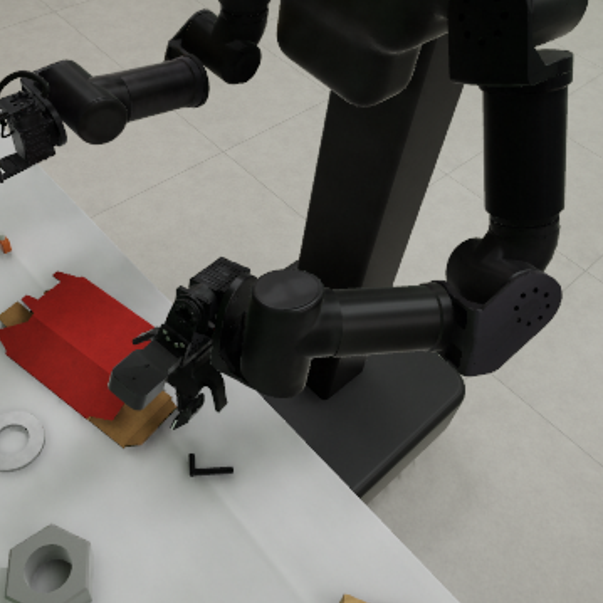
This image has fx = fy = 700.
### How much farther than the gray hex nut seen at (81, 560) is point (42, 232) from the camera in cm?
34.2cm farther.

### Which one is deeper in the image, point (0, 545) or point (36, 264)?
point (36, 264)

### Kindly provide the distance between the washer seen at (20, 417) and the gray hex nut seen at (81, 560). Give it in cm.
roughly 22.7cm

